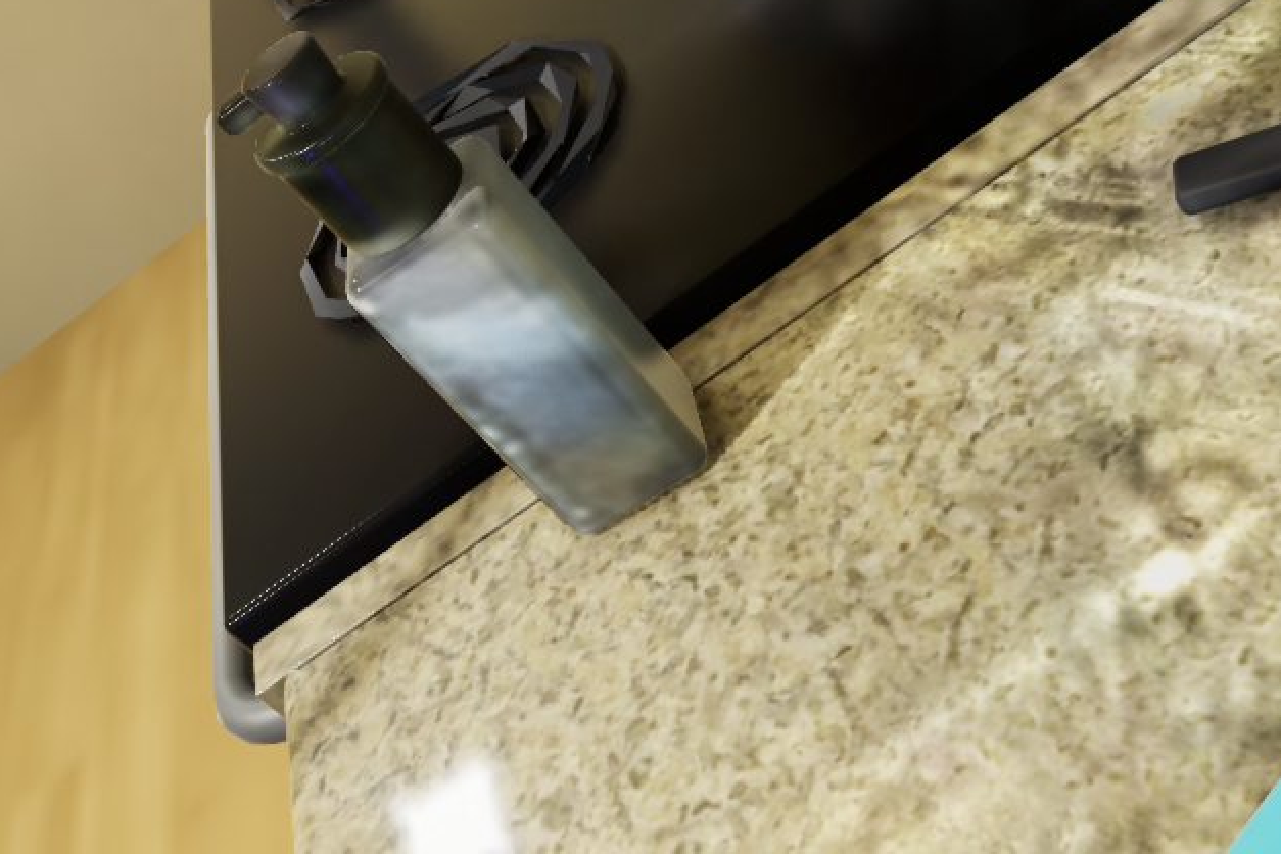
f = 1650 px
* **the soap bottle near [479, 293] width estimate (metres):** 0.065
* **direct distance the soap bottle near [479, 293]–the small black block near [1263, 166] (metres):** 0.225
